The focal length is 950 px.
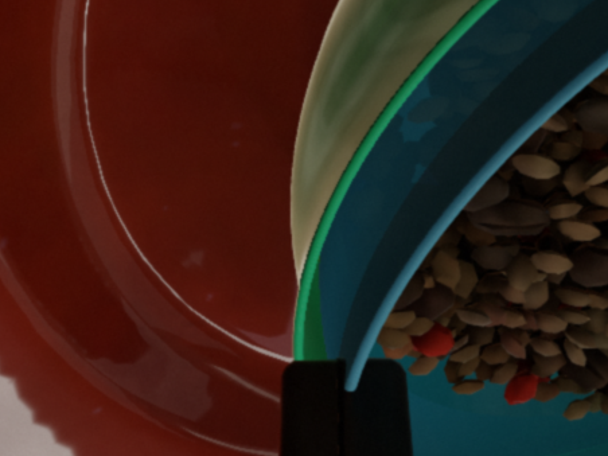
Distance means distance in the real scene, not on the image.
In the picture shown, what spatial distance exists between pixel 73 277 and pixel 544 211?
0.08m

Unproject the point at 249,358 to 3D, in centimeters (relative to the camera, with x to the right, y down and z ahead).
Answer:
(-1.1, 2.5, 18.4)

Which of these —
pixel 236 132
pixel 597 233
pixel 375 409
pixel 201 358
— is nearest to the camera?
pixel 375 409

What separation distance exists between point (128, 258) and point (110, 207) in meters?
0.01

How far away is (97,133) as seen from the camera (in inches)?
5.67

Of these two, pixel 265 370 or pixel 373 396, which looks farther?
pixel 265 370

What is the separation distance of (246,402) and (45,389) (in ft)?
0.14

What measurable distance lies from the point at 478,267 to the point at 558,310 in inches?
0.54

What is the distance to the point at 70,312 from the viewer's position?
0.15 meters

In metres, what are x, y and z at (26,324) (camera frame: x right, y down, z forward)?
(-0.044, 0.015, 0.149)

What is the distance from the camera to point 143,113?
0.471 ft

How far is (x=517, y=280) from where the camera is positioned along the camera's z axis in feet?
0.43

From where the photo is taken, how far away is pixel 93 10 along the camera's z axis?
0.430 feet

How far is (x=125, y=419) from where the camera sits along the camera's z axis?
0.17m

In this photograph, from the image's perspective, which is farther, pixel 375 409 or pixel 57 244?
pixel 57 244

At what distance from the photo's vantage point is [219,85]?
14.3cm

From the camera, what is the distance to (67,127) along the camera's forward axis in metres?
0.14

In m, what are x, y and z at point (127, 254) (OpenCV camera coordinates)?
(-0.030, 0.005, 0.160)

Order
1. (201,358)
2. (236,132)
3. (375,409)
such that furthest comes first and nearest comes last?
(201,358) > (236,132) > (375,409)

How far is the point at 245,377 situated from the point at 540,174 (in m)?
0.08

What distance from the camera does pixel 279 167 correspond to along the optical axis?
0.15m

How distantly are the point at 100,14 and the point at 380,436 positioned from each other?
7.5 cm
